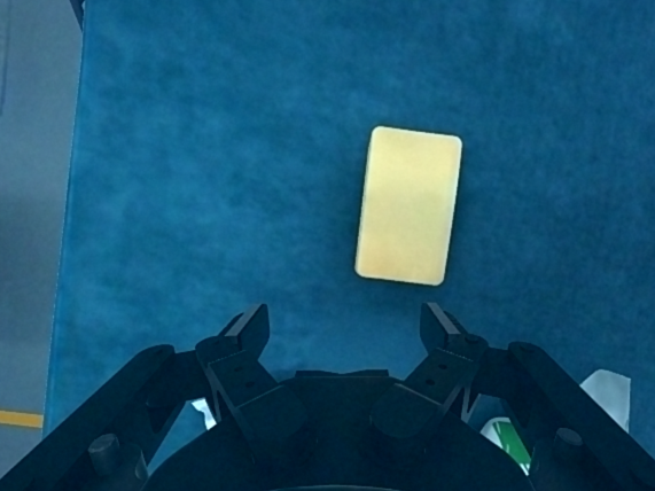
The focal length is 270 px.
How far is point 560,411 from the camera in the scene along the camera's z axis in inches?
2.36

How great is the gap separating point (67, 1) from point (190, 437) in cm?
145.3

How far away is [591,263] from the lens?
216mm

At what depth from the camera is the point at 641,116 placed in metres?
0.222

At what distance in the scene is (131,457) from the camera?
0.067 metres

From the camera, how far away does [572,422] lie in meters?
0.056

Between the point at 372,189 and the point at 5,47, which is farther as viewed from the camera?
the point at 5,47

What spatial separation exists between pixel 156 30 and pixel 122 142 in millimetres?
94

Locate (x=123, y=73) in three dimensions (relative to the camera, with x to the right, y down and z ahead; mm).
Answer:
(-160, -134, 252)

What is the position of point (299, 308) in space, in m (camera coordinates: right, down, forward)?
(-0.021, 0.057, 0.231)

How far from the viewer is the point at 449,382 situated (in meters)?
0.067

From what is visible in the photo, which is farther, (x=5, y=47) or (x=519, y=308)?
(x=5, y=47)

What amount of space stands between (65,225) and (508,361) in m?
0.326

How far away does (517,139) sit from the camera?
0.747ft

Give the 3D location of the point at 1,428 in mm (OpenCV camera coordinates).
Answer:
(-1130, 657, 1000)

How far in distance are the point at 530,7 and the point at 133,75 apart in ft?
1.095

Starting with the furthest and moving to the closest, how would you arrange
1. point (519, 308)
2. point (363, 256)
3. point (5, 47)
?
point (5, 47) → point (519, 308) → point (363, 256)

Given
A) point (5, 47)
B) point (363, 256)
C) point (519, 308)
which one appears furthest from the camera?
point (5, 47)

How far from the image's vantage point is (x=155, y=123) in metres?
0.248

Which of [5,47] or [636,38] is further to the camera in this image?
[5,47]

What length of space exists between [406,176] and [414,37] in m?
0.130

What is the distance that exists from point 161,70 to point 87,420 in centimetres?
26.6

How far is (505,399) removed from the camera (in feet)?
0.291
